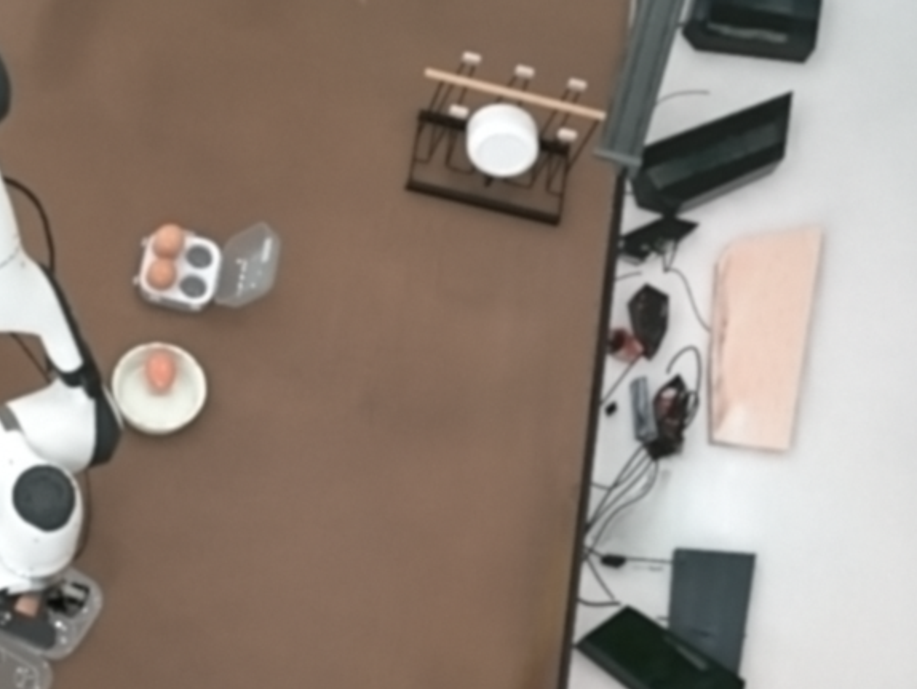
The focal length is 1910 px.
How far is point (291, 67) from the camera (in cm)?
274.0
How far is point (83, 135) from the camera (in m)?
2.642
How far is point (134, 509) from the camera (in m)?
2.440
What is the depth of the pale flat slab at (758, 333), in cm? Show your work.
Physical size ~ 14.3 cm
Edges: (709, 326), (804, 341)
Size in pixels = sqrt((804 - 709)**2 + (341 - 326)**2) = 96 px
Distance from the camera = focal length * physical size / size in pixels = 1910 * 14.3 / 96 = 284.5 cm
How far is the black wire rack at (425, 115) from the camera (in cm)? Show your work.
Physical size ~ 20.9 cm
Edges: (487, 209), (521, 65)
Size in pixels = sqrt((521 - 487)**2 + (209 - 65)**2) = 148 px
Distance from the camera = focal length * physical size / size in pixels = 1910 * 20.9 / 148 = 269.7 cm
